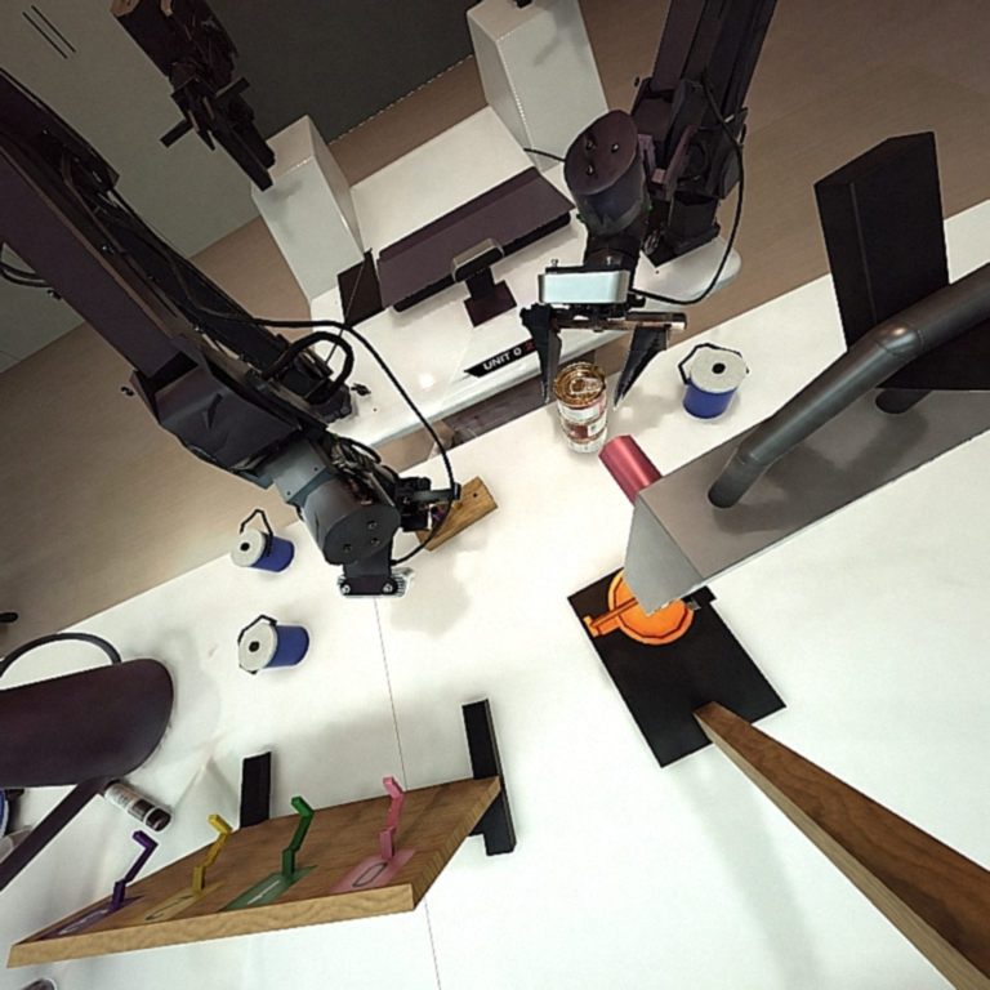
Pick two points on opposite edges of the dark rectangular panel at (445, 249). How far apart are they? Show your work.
True span ≈ 35.4 cm
Edges: (379, 285), (558, 190)
Span in the image = √((558 - 379)² + (285 - 190)²) = 203 px
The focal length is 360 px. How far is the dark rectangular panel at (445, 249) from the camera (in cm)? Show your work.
Distance = focal length · true span / span in the image = 360 · 35.4 / 203 = 62.8 cm
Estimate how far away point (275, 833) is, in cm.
35.5
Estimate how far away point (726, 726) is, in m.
0.263
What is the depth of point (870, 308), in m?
0.035
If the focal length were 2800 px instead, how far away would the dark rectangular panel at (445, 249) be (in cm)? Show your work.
Distance = focal length · true span / span in the image = 2800 · 35.4 / 203 = 488.3 cm
